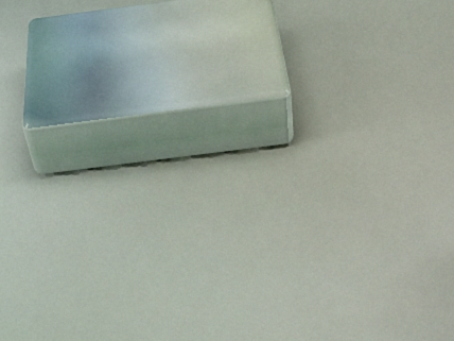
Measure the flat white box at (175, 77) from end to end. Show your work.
Physical span ~ 12.2 cm
Edge pixels: (24, 97), (285, 64)
Span in pixels = sqrt((285 - 24)**2 + (97 - 64)**2) = 263 px
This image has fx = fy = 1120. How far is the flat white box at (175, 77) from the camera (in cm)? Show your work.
Depth = focal length * physical span / span in pixels = 1120 * 12.2 / 263 = 52.0 cm
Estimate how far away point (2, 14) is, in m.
0.627
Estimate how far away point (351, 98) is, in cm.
54.3
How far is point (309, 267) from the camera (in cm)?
47.2
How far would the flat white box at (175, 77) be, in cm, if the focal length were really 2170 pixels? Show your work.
Depth = focal length * physical span / span in pixels = 2170 * 12.2 / 263 = 100.7 cm
